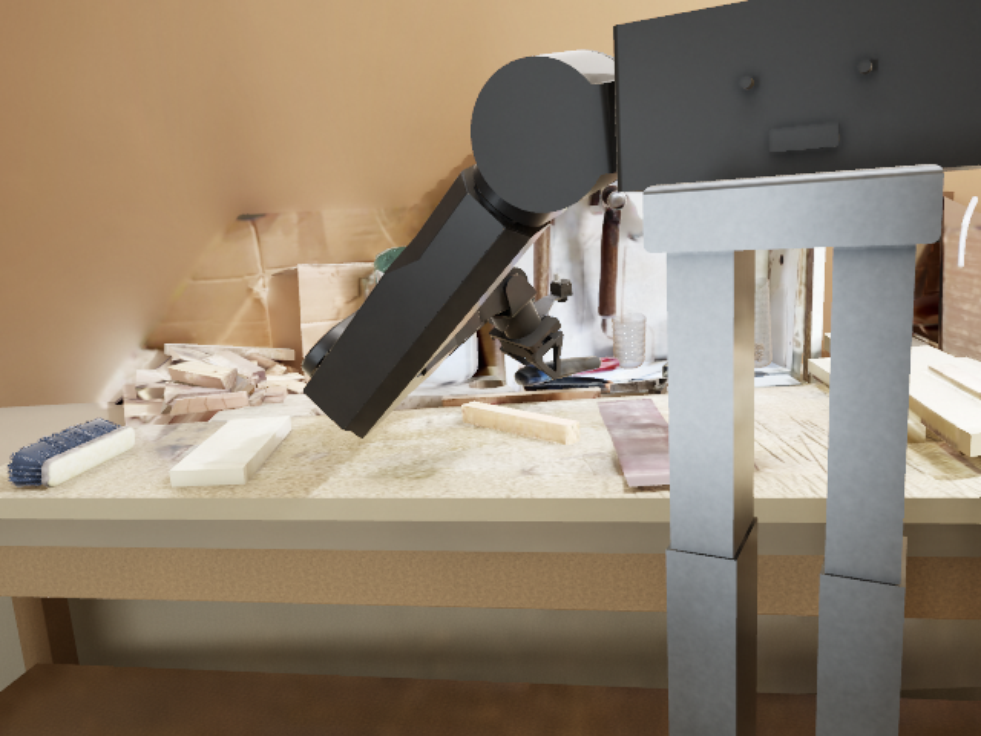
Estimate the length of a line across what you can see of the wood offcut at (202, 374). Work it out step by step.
Physical size ≈ 12.4 cm
Edge pixels: (168, 368), (235, 380)
Apparent size = √((235 - 168)² + (380 - 368)²) = 68 px
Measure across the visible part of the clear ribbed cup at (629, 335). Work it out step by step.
Physical size ≈ 11.4 cm
Edge pixels: (629, 312), (629, 369)
Apparent size = 369 - 312 = 57 px
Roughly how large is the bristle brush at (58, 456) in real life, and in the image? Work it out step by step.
Physical size ≈ 16.3 cm
Edge pixels: (9, 480), (121, 426)
Apparent size = √((121 - 9)² + (480 - 426)²) = 124 px
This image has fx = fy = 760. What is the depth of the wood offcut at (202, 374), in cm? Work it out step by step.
Depth = focal length × physical size / apparent size = 760 × 12.4 / 68 = 138.6 cm
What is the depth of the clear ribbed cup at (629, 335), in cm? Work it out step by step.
Depth = focal length × physical size / apparent size = 760 × 11.4 / 57 = 152.0 cm
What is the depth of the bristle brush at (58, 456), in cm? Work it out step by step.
Depth = focal length × physical size / apparent size = 760 × 16.3 / 124 = 99.9 cm
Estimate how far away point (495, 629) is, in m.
1.66
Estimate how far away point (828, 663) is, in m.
0.47
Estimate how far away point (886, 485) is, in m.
0.43
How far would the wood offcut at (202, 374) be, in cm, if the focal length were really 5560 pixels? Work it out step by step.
Depth = focal length × physical size / apparent size = 5560 × 12.4 / 68 = 1013.9 cm
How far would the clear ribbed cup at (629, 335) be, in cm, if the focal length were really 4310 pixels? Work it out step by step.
Depth = focal length × physical size / apparent size = 4310 × 11.4 / 57 = 862.0 cm
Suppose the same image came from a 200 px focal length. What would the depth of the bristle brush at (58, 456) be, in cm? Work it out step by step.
Depth = focal length × physical size / apparent size = 200 × 16.3 / 124 = 26.3 cm
